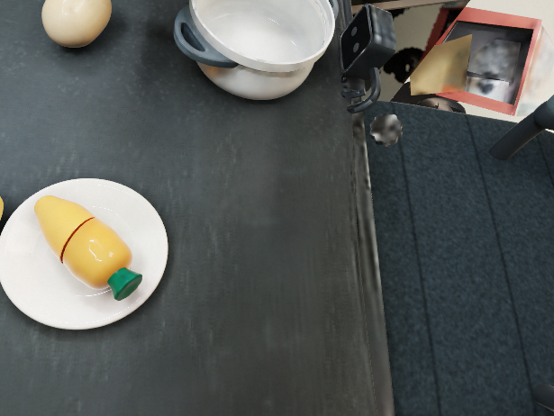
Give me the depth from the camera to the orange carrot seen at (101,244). 25.5 centimetres.
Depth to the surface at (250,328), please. 29.9 centimetres.
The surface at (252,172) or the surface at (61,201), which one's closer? The surface at (61,201).
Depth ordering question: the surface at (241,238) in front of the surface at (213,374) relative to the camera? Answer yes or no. No.
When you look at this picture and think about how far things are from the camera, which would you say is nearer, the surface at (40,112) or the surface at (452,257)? The surface at (40,112).
